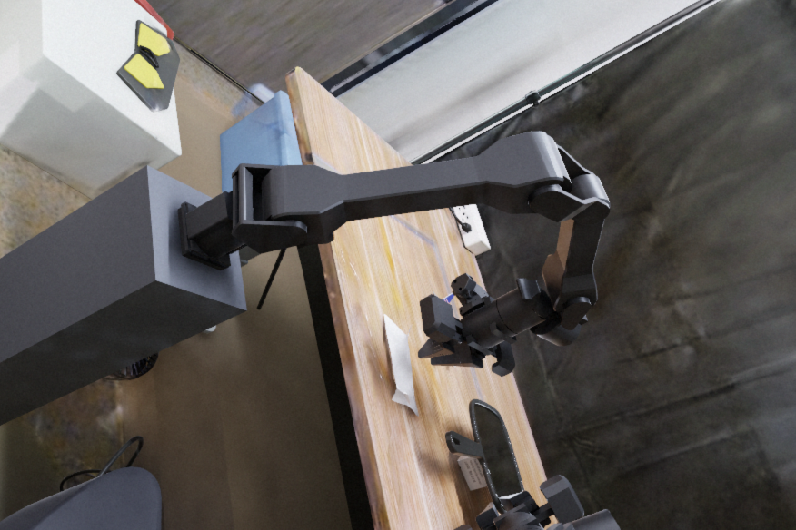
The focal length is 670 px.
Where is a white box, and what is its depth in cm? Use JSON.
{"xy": [76, 35], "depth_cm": 163.2}
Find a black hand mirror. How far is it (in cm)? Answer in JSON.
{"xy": [493, 447], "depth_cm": 108.5}
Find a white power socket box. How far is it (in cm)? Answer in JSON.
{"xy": [469, 236], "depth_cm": 165.3}
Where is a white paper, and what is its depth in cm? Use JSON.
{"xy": [402, 374], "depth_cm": 101.5}
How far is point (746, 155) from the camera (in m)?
1.426
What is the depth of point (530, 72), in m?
2.628
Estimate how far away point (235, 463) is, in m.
1.958
